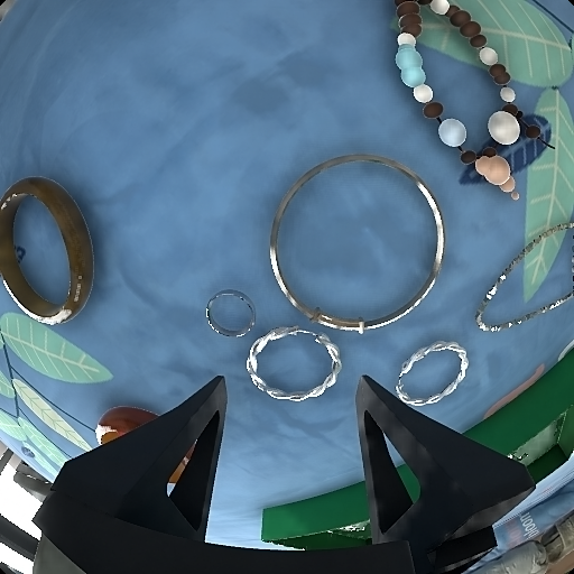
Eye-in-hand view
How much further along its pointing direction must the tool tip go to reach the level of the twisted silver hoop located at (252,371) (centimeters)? around 1.0 centimeters
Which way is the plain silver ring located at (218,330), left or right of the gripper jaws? left
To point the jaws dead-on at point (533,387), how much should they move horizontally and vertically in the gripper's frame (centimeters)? right by 17.3 centimeters, down by 3.6 centimeters
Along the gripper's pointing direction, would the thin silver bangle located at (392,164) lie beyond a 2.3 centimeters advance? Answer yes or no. no
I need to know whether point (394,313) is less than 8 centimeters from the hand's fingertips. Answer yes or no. yes
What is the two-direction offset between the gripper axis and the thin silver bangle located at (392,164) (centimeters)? right by 3.5 centimeters, up by 8.8 centimeters
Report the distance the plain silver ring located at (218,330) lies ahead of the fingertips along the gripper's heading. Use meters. around 0.011 meters
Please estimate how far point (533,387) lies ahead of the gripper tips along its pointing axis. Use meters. around 0.012 meters
